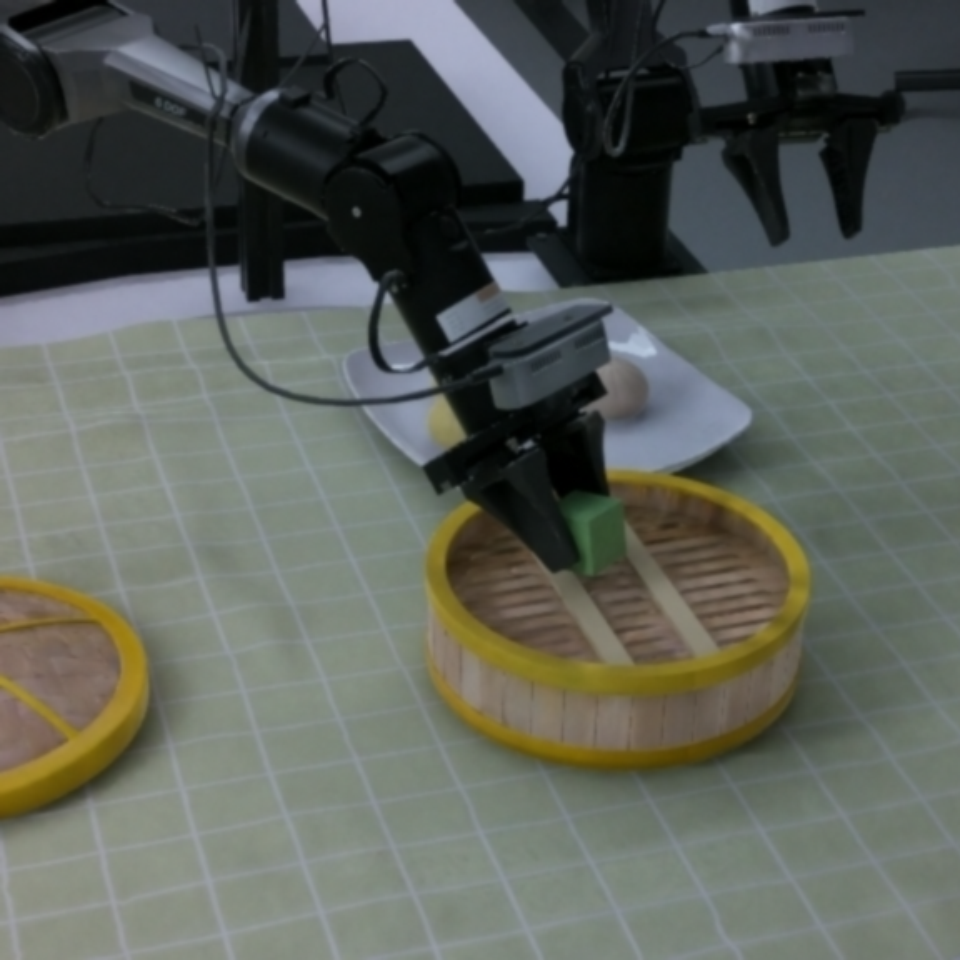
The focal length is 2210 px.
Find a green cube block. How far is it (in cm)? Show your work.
Location: (589, 525)
Opposite edges: (589, 493), (597, 573)
Apparent size = sqrt((597 - 589)^2 + (573 - 493)^2) = 80 px
Real size ≈ 4.8 cm
Depth = focal length * real size / apparent size = 2210 * 4.8 / 80 = 132.6 cm
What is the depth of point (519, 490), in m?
1.252
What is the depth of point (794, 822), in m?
1.175
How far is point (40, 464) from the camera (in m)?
1.447
